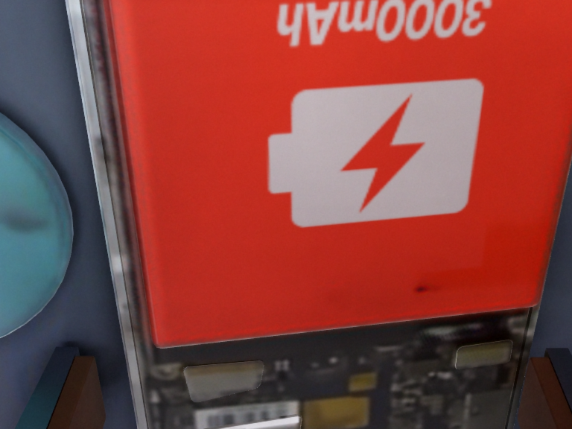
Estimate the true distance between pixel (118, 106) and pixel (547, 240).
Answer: 7.1cm
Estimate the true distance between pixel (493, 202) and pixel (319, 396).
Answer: 4.7cm
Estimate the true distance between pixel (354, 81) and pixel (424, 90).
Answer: 1.0cm
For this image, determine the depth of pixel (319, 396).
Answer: 13.4cm
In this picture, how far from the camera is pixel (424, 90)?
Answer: 10.5cm
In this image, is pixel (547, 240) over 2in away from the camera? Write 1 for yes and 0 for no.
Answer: 1
